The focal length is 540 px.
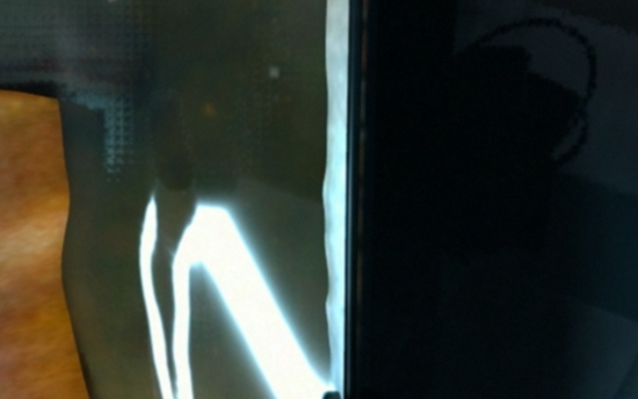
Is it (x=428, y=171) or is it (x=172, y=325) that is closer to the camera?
(x=172, y=325)

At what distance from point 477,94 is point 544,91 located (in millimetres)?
20

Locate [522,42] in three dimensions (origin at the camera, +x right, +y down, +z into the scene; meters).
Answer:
(0.063, -0.048, 0.167)

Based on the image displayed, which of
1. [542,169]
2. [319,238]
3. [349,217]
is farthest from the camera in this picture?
[542,169]

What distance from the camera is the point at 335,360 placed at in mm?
109

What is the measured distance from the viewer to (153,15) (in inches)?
4.22

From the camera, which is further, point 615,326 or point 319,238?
point 615,326

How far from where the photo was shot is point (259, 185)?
0.354 ft

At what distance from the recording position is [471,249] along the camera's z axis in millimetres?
183

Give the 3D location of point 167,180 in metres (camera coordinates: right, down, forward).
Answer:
(-0.031, -0.004, 0.113)

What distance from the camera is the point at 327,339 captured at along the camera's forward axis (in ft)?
0.362

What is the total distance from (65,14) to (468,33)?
0.115m

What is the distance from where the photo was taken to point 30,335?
120 mm

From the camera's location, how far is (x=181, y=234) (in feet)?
0.377

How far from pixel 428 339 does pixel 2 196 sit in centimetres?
14.2

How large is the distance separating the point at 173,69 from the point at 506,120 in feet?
0.358

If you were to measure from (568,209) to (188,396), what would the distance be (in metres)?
0.128

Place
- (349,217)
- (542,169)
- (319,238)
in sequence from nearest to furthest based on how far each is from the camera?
(349,217)
(319,238)
(542,169)

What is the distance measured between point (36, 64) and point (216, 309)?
63mm

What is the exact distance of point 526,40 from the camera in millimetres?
167

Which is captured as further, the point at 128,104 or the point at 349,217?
the point at 128,104

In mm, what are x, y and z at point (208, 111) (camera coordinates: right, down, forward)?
(-22, -17, 108)

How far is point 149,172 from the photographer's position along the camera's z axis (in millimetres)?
113
